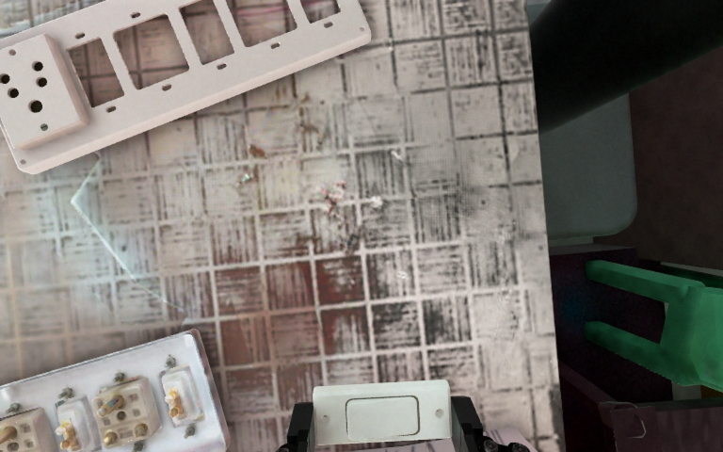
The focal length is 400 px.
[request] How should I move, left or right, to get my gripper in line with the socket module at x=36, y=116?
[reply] left
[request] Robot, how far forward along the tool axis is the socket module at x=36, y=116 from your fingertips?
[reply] 4.0 in
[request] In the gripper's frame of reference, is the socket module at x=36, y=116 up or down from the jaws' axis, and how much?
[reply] 4.8 in up
